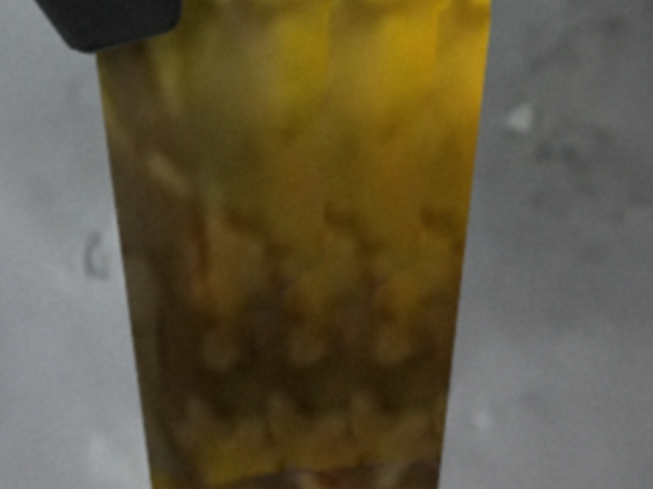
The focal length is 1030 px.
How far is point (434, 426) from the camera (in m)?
0.14
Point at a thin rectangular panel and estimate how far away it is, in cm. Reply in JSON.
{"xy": [265, 442], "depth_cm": 14.5}
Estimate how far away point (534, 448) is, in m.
0.29
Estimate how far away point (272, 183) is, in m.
0.14
